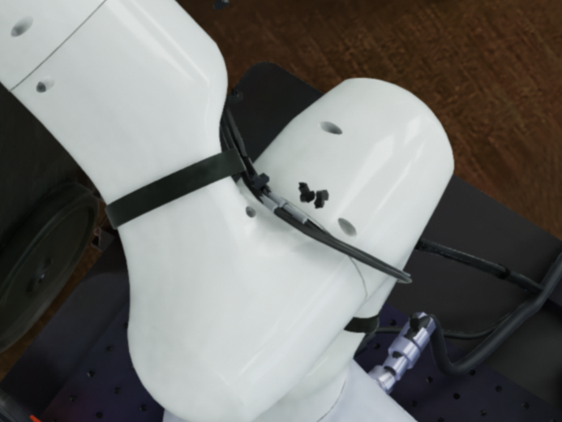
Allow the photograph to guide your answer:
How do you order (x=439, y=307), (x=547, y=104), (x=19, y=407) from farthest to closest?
(x=547, y=104) > (x=439, y=307) > (x=19, y=407)

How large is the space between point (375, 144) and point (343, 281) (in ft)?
0.287

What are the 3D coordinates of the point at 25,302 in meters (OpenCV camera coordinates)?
(-0.310, 0.111, 2.333)

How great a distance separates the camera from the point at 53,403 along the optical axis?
1.534 m

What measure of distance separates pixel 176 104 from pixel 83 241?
1294 mm

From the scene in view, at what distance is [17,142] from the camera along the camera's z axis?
2.024 m

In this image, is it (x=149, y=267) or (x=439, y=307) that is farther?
(x=439, y=307)

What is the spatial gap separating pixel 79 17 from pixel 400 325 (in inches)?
22.38

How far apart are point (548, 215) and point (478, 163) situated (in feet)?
0.379

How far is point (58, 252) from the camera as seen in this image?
7.660 feet

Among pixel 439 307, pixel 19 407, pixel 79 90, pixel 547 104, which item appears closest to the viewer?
pixel 79 90

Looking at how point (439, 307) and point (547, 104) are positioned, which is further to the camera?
point (547, 104)

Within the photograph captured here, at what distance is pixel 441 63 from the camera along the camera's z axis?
2.638m

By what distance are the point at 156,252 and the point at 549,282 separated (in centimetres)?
55.5

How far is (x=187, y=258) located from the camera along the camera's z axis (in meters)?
1.124

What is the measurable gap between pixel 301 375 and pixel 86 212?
1.214 metres

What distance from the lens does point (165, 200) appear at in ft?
3.686

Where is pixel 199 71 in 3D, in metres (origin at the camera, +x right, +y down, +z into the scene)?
(-0.048, -0.082, 1.133)

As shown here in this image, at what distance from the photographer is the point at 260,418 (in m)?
1.317

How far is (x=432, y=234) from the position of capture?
5.400 ft

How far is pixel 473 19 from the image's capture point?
2673 millimetres

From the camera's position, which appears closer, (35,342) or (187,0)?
(35,342)

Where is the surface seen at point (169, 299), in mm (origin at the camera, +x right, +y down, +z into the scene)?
(-65, 52, 1126)
